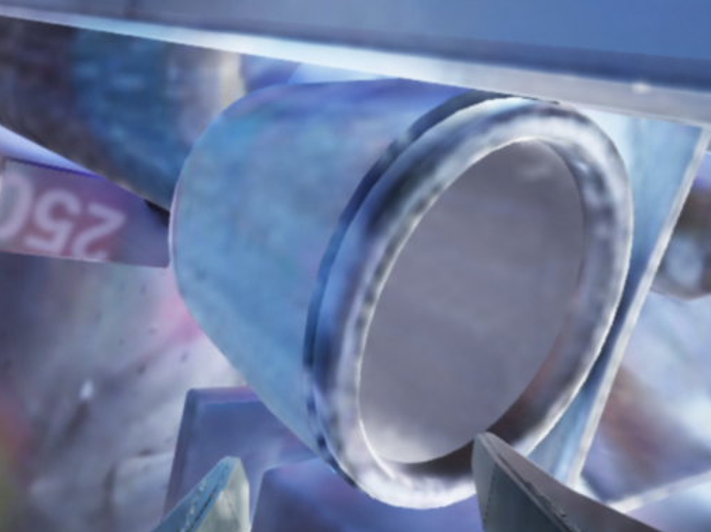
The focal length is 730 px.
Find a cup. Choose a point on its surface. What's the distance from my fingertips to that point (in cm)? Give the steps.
Where the fingertips would meet: pixel (355, 438), depth: about 14.1 cm
Cup: pixel (432, 255), depth: about 27.2 cm
Forward = object depth - fingertip depth = 27.2 - 14.1 = 13.1 cm
Right of the fingertips: about 2.9 cm
Down from the fingertips: about -5.0 cm
Total distance = sqrt(forward^2 + right^2 + down^2) = sqrt(13.1^2 + 2.9^2 + (-5.0)^2) = 14.3 cm
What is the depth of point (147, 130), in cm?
31.8
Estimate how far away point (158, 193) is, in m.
0.346
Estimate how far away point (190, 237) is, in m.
0.218
